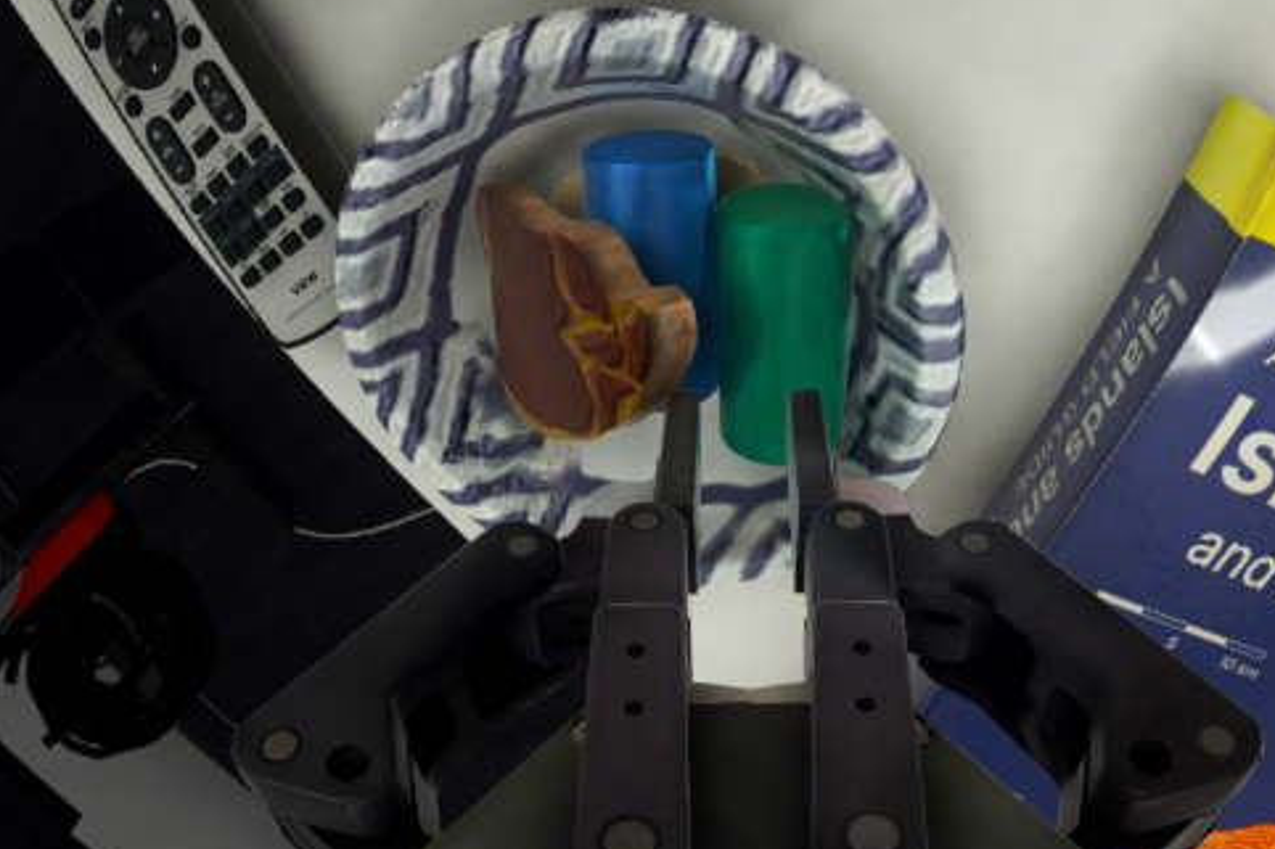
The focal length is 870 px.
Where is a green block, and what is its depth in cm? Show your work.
Position in the image: (757, 231)
Endpoints: (716, 323), (851, 323)
Size in pixels = 851 - 716 = 135 px
Physical size: about 3.0 cm
Distance = focal length * physical size / size in pixels = 870 * 3.0 / 135 = 19.3 cm
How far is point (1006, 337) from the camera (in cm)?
22.1
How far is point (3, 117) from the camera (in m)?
1.09
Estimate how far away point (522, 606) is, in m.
0.12
